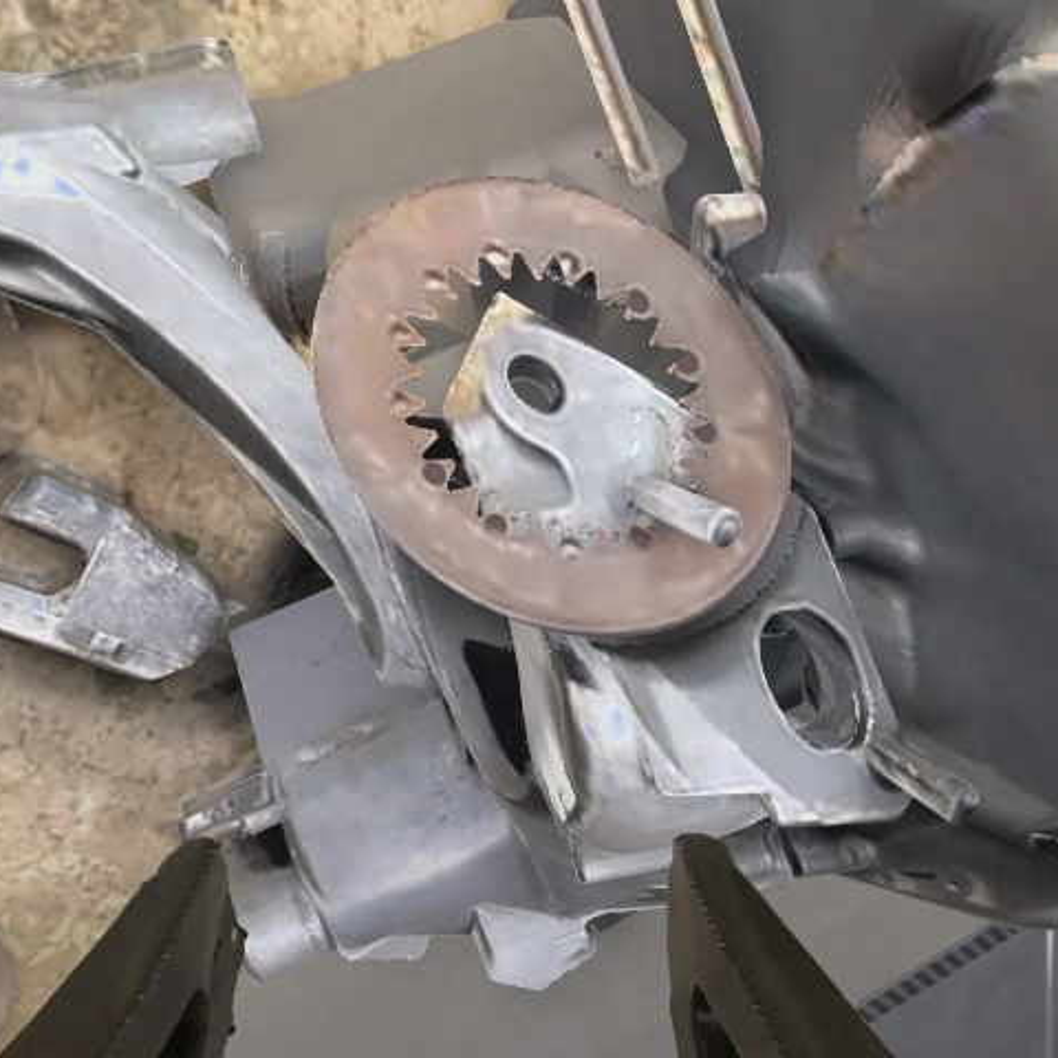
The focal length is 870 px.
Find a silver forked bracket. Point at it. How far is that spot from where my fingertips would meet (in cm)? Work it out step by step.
Where the fingertips would meet: at (448, 873), depth ≈ 9.7 cm
Silver forked bracket: at (164, 620), depth ≈ 36.1 cm
Ahead = object depth − fingertip depth = 36.1 − 9.7 = 26.4 cm
Right of the fingertips ≈ -11.7 cm
Down from the fingertips ≈ -0.1 cm
Total distance = √(ahead² + right² + down²) = √(26.4² + (-11.7)² + (-0.1)²) = 28.9 cm
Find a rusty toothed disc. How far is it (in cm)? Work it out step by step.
Position in the image: (371, 371)
Edge pixels: (367, 222), (736, 591)
Span in pixels = √((736 − 367)² + (591 − 222)²) = 522 px
Physical span ≈ 11.5 cm
Depth = focal length × physical span / span in pixels = 870 × 11.5 / 522 = 19.2 cm
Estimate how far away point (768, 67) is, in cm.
19.5
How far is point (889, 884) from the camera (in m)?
0.261
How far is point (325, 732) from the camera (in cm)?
31.3
